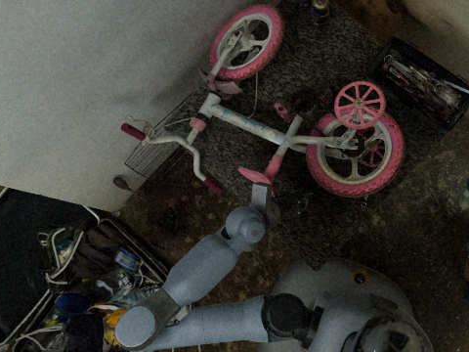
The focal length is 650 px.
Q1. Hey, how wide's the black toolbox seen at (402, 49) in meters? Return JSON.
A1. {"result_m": 0.16}

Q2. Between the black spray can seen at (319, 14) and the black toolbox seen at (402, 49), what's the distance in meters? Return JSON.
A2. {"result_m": 0.28}

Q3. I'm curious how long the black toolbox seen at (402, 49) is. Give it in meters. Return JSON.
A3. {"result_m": 0.32}

